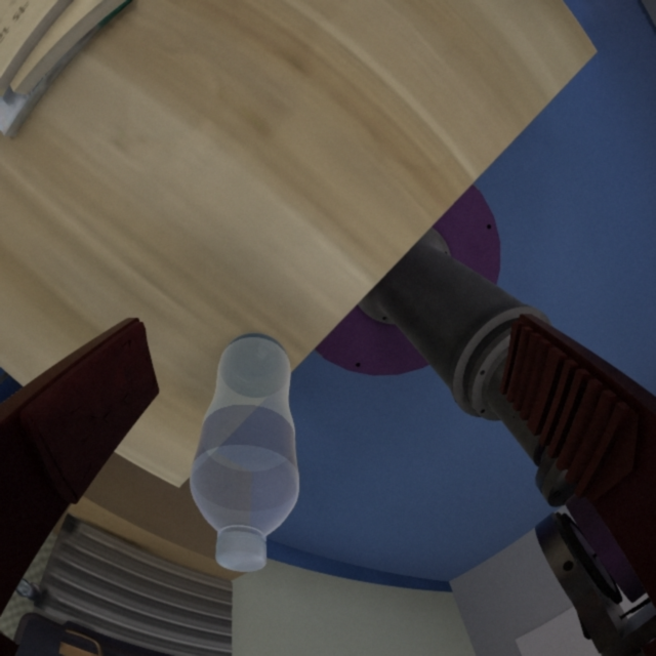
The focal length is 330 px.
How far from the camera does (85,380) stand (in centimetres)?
5.1

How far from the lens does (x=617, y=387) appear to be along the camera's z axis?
40 millimetres

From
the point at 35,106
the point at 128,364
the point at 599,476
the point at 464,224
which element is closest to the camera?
the point at 599,476

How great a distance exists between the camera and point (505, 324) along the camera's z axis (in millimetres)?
335

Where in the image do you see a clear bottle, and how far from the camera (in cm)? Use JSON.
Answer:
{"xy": [253, 405], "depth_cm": 20.4}

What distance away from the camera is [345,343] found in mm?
802

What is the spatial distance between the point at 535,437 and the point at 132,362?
31.5 cm

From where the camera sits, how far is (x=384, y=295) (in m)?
0.60

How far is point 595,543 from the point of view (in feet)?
0.46

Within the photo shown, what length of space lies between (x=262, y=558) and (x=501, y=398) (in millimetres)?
282

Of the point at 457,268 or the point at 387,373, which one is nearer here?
the point at 457,268

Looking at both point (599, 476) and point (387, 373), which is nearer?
point (599, 476)

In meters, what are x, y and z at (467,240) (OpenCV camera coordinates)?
(0.336, -0.211, 0.728)

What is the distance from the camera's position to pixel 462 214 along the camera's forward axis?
2.293 ft

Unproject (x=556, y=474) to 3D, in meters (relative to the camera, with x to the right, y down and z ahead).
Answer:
(0.187, 0.120, 0.208)

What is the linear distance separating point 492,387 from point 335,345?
0.50m

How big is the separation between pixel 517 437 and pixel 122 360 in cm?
34.4

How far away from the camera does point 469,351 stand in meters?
0.35
